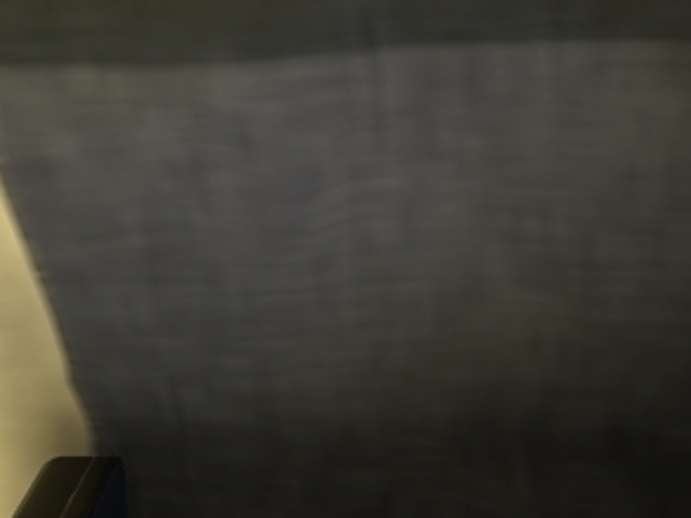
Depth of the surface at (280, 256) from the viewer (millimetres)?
136 millimeters
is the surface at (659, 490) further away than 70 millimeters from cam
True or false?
True
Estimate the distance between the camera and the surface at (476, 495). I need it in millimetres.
141 millimeters
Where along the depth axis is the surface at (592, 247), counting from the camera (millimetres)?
133 millimeters
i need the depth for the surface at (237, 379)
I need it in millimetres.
143 millimeters
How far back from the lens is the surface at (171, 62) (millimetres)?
127 millimeters
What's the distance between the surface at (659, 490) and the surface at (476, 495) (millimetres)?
15 millimeters
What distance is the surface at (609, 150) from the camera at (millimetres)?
129 millimeters
